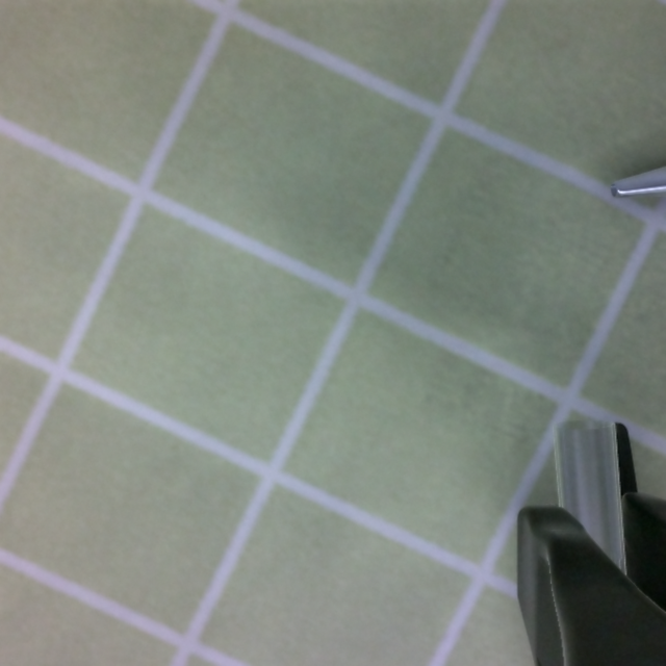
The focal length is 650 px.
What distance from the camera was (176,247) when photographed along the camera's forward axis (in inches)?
5.10

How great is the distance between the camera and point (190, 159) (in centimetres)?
12.8

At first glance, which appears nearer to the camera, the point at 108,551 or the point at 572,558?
the point at 572,558

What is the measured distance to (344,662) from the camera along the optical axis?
132mm

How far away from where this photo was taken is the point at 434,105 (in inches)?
5.05

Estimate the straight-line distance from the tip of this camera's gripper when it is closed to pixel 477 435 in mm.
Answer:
27

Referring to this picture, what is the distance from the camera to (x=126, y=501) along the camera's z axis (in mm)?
131

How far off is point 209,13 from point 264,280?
5.4 cm

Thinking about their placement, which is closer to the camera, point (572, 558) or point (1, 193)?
point (572, 558)

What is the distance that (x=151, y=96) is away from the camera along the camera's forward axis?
0.128 metres

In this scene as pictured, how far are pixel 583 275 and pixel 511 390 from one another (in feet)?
0.088

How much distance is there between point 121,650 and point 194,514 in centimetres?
3.2

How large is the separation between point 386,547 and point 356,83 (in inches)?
3.65

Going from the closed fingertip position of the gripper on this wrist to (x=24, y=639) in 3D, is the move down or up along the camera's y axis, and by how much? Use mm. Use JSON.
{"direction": "down", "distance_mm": 25}

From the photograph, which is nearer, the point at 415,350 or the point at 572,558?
the point at 572,558

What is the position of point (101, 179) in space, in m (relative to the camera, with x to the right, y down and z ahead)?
(-0.046, -0.030, 0.129)

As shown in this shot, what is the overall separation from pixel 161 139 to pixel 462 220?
0.061 meters

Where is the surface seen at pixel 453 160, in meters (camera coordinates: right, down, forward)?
(0.024, -0.034, 0.129)

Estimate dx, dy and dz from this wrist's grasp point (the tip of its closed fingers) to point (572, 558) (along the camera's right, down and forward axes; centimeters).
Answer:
(-1.1, -0.6, -2.6)

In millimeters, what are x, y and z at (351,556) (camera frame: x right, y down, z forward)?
(4, 45, 131)

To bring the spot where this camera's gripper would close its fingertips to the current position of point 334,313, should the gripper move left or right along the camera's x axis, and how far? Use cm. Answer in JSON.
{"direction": "left", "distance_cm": 4.4}

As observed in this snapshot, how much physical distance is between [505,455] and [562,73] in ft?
0.250

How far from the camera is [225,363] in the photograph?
13.0 cm

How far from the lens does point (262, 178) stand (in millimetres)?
128

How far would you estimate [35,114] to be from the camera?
0.128m
